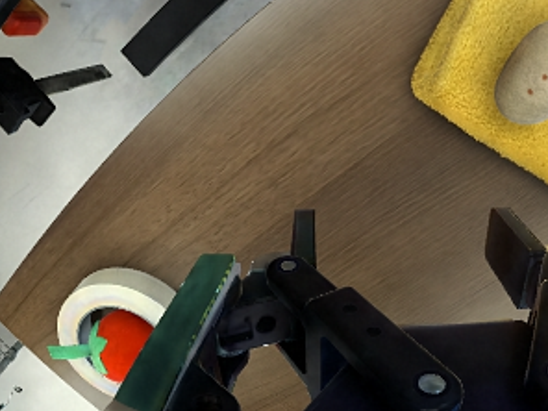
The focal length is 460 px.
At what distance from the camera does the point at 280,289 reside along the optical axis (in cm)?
11.4

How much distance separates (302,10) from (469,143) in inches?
5.03

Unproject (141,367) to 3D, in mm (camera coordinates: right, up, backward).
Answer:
(-26, -30, -81)

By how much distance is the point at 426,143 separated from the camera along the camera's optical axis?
0.268 metres

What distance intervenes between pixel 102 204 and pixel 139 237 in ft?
0.115

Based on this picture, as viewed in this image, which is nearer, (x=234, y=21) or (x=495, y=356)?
(x=495, y=356)

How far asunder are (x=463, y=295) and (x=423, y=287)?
0.031 metres

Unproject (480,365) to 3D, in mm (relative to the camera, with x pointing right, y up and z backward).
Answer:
(41, -32, -82)

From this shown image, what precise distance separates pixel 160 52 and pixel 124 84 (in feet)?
0.514

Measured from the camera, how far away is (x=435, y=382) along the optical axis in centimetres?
7.1

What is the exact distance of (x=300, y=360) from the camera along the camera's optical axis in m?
0.118

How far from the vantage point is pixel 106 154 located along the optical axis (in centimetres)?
105.9

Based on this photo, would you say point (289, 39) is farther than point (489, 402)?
Yes

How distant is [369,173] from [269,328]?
0.582 ft

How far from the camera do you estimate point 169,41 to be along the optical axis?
0.872 metres

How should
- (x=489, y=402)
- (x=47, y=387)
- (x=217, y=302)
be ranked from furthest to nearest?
1. (x=47, y=387)
2. (x=217, y=302)
3. (x=489, y=402)

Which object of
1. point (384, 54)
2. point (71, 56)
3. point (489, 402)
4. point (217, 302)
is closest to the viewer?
point (489, 402)

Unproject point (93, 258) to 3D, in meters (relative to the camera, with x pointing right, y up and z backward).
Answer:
(-0.134, -0.036, -0.323)

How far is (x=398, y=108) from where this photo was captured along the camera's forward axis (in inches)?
10.34

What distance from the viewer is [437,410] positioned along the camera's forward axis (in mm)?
67

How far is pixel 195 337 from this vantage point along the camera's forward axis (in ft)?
0.297

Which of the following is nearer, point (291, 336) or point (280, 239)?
point (291, 336)

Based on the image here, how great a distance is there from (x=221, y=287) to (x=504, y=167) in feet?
0.747
